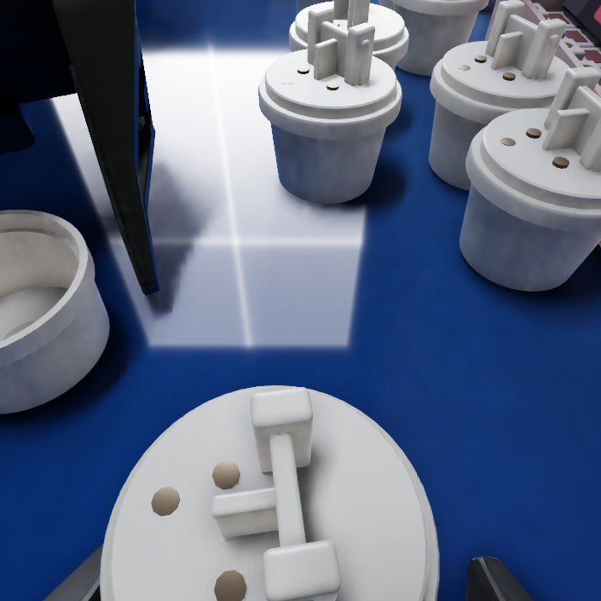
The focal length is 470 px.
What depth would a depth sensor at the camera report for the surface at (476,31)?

It's 11.5 in away.

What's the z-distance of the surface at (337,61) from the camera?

Around 6.1 in.

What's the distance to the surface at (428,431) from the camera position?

I'd estimate 4.8 in.

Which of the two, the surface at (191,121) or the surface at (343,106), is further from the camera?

The surface at (191,121) sits farther back.

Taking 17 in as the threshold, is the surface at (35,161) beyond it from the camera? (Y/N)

N

